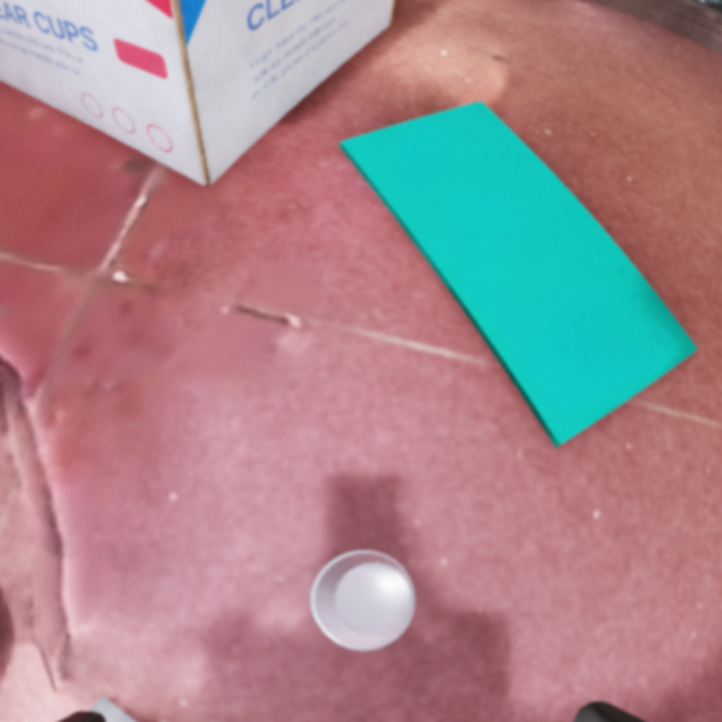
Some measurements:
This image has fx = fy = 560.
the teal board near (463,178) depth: 353 millimeters
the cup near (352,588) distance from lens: 178 millimeters
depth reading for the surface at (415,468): 276 millimeters
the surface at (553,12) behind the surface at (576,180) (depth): 111 millimeters
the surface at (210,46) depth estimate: 256 millimeters
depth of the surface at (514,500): 273 millimeters
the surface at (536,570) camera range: 259 millimeters
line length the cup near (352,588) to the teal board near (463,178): 273 millimeters
